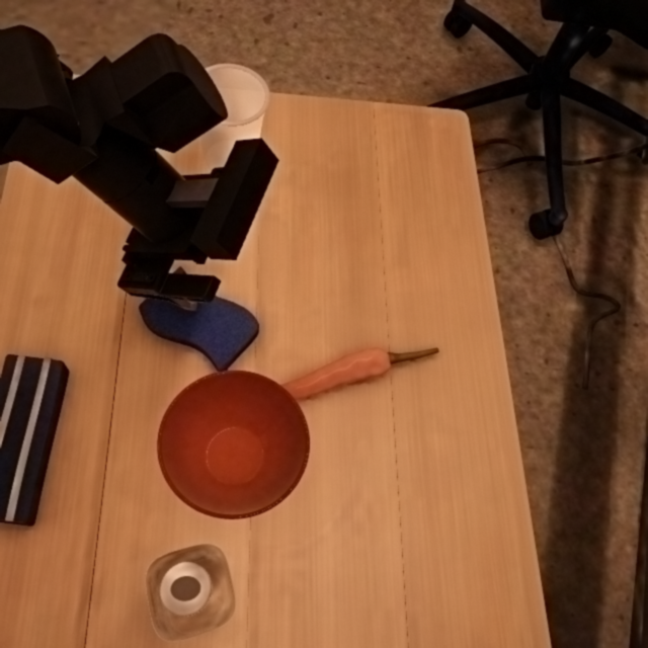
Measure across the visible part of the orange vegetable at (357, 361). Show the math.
True size ≈ 3.2 cm
Edges: (354, 351), (363, 379)
Apparent size = √((363 − 354)² + (379 − 351)²) = 29 px
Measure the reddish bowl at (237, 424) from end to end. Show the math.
True size ≈ 14.3 cm
Edges: (157, 444), (309, 444)
Apparent size = 309 − 157 = 152 px
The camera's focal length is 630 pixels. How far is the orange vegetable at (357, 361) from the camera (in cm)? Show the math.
Distance = focal length × true size ÷ apparent size = 630 × 3.2 ÷ 29 = 69.5 cm
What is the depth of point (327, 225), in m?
0.794
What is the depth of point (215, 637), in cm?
59.0
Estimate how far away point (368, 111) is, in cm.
88.0
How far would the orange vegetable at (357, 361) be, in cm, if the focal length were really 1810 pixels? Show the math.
Distance = focal length × true size ÷ apparent size = 1810 × 3.2 ÷ 29 = 199.7 cm
